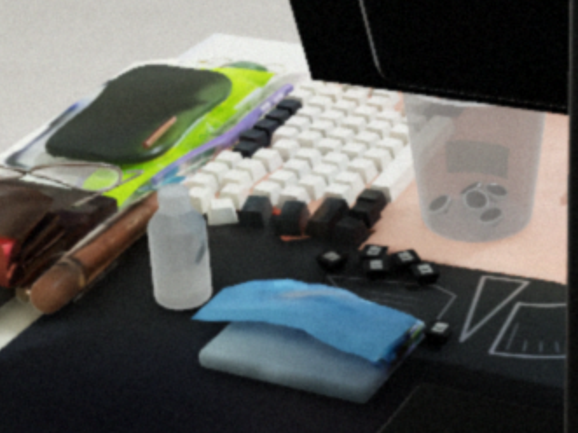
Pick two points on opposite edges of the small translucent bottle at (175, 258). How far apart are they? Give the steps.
Real span ~ 3.3 cm
Edges: (150, 261), (209, 255)
Span in pixels = sqrt((209 - 150)**2 + (261 - 255)**2) = 59 px
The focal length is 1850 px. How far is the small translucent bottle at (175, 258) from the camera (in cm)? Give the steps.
Depth = focal length * real span / span in pixels = 1850 * 3.3 / 59 = 103.5 cm
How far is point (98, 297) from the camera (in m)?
1.073
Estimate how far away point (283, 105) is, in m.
1.286
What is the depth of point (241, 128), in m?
1.262
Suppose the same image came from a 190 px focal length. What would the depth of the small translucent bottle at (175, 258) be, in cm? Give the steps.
Depth = focal length * real span / span in pixels = 190 * 3.3 / 59 = 10.6 cm
